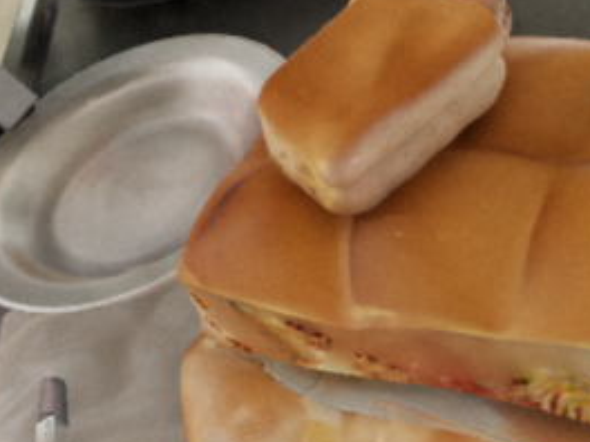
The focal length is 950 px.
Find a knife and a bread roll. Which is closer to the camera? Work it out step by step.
Knife: at (50, 414), depth ≈ 46.0 cm
Bread roll: at (345, 119), depth ≈ 32.9 cm
Depths: 32.9 < 46.0
Closer to the camera: bread roll
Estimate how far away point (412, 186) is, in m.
0.344
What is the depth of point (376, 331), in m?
0.333
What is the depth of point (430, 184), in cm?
34.1
